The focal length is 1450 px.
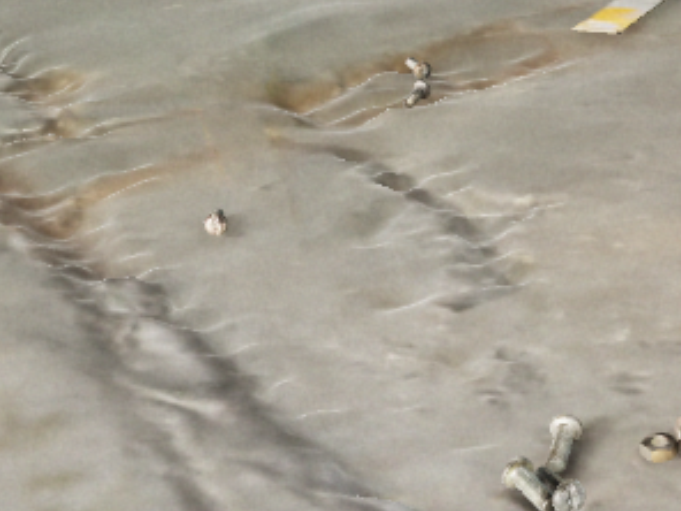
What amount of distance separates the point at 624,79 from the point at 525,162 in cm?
8.2

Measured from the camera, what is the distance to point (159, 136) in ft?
1.70

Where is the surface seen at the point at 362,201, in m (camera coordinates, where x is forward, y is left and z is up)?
(0.448, -0.007, 0.017)

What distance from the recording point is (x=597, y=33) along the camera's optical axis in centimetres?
57.2

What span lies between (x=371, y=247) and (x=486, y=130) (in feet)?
0.29

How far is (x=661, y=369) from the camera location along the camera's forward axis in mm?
328

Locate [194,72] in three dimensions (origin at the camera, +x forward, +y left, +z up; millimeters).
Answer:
(577, 56, 71)

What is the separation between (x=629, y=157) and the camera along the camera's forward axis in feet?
1.47

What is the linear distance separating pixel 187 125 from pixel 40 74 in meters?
0.11

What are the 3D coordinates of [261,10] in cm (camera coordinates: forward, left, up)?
(64.6, 3.4, 10.7)

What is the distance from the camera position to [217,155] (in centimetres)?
50.2

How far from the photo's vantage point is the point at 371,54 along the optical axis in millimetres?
580

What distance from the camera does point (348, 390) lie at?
0.34 meters

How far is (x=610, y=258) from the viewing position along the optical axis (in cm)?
38.4

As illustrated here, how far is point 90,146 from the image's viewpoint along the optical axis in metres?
0.52
